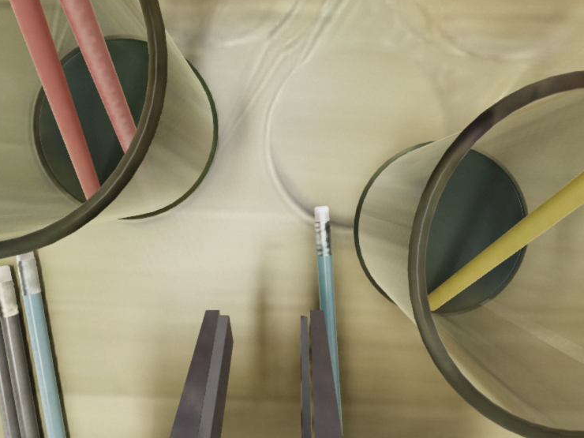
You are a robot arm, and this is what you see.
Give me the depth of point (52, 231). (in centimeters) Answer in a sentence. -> Point (52, 231) lies at roughly 9.1 cm from the camera.
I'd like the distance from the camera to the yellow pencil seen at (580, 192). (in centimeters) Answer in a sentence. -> Along the camera's viewing axis, the yellow pencil seen at (580, 192) is 11.2 cm out.
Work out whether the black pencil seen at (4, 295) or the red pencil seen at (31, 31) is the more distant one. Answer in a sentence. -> Between the red pencil seen at (31, 31) and the black pencil seen at (4, 295), the one that lies farther from the camera is the black pencil.
